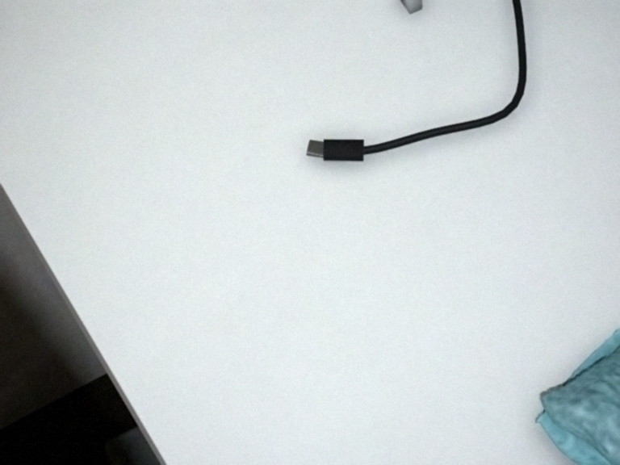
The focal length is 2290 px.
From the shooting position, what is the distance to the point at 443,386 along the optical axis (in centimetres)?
96.3

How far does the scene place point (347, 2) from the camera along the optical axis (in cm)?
106.2

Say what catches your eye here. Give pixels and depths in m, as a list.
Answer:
- black charging cable [324,148]: 1.015 m

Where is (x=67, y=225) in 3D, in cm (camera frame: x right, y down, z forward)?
(-10.7, -0.3, 101.1)

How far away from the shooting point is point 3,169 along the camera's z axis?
1027 millimetres

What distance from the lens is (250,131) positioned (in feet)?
3.379

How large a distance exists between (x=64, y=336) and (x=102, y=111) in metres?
0.793

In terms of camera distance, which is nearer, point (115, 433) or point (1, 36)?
point (1, 36)

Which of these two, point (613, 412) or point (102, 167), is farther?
point (102, 167)

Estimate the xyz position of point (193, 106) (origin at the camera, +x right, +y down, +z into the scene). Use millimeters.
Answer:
(-53, -57, 1038)

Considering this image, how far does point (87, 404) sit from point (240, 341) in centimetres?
93.4

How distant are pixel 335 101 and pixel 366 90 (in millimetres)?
15

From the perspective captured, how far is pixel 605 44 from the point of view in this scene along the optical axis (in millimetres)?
1043

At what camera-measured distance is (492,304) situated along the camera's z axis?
3.218 feet

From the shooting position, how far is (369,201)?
100.9cm

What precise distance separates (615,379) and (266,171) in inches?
7.66

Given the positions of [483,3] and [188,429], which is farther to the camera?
[483,3]

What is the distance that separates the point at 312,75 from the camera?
1.043 meters
